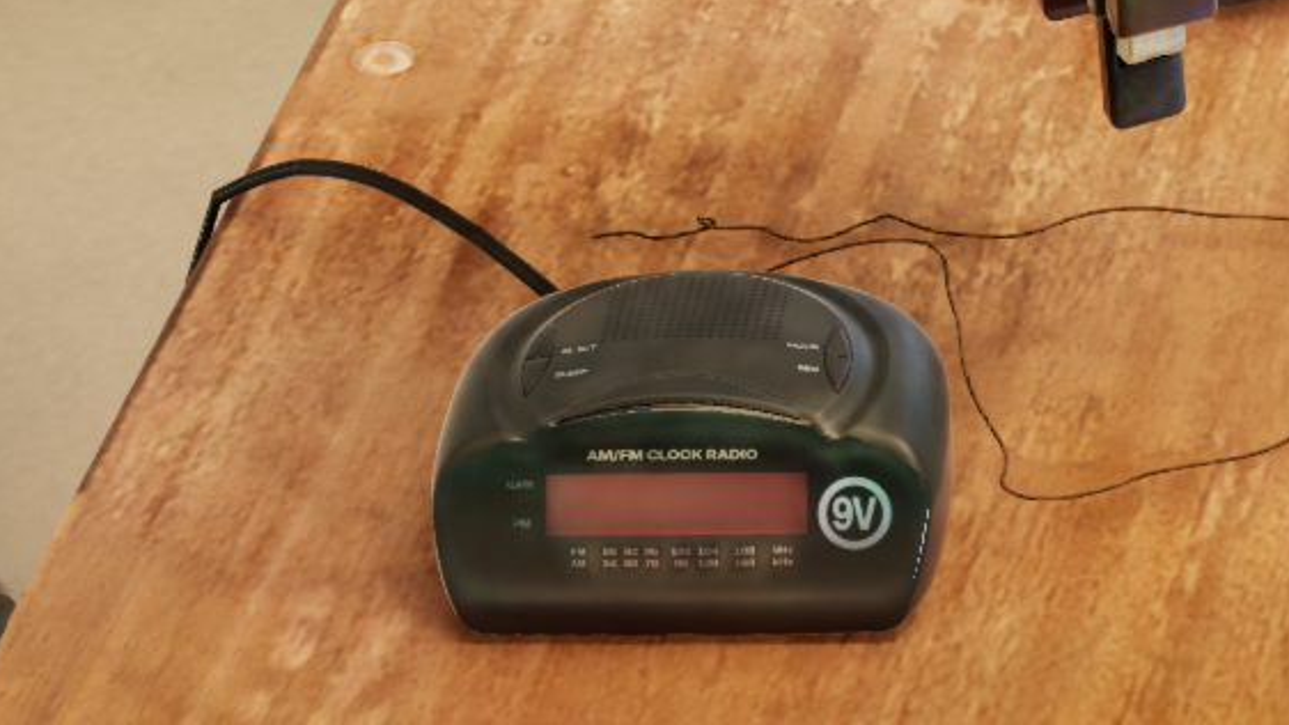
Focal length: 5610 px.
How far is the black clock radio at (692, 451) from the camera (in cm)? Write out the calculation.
True size ≈ 13.5 cm
Edges: (435, 451), (953, 451)
Size in pixels = 953 - 435 = 518 px
Depth = focal length * true size / size in pixels = 5610 * 13.5 / 518 = 146.2 cm
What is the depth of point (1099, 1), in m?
1.486
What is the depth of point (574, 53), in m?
1.701
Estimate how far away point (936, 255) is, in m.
1.596
